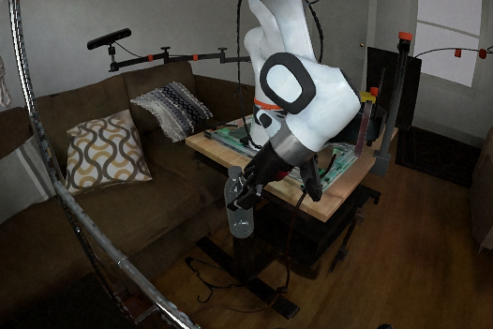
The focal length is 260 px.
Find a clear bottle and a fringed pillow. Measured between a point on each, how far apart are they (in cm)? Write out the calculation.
Clear bottle: at (242, 227), depth ≈ 58.4 cm
Fringed pillow: at (177, 108), depth ≈ 154.5 cm
Offset in the image plane ≈ 51.6 cm
Depth offset = 154.5 - 58.4 = 96.1 cm
Straight-line distance = sqrt(offset in the image plane^2 + depth offset^2) = sqrt(51.6^2 + 96.1^2) = 109.1 cm
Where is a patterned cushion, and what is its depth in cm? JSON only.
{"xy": [95, 152], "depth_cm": 109.9}
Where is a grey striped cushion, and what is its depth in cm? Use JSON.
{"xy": [0, 179], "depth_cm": 90.5}
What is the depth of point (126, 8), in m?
1.78
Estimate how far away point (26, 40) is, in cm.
126.8
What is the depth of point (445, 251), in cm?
113.4
